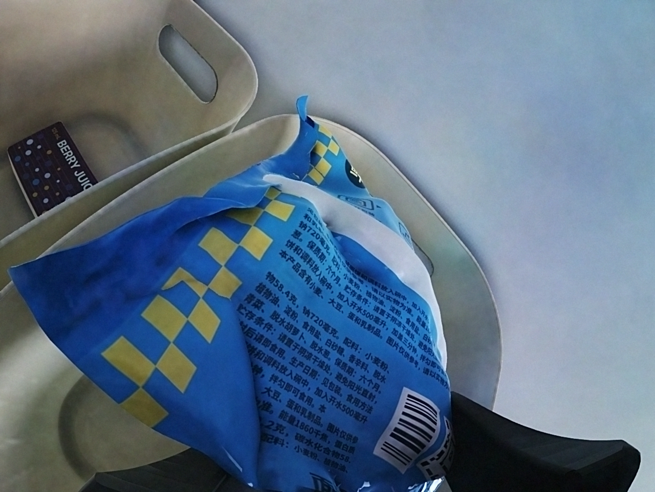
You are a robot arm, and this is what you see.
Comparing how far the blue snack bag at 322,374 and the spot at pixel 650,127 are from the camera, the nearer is the blue snack bag at 322,374.
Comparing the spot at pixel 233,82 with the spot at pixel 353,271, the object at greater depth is the spot at pixel 233,82.
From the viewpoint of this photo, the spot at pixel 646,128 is 3.7 inches away.
